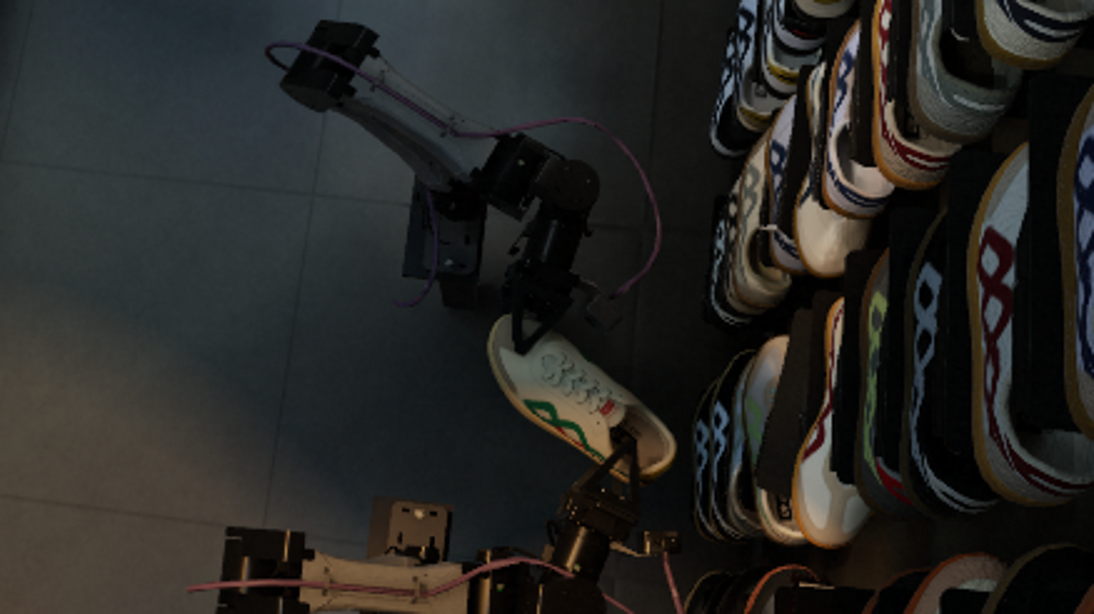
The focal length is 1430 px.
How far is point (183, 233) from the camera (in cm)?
263.4
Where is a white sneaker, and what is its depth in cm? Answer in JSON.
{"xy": [578, 403], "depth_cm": 154.9}
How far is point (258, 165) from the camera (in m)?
2.661
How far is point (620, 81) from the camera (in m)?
2.654
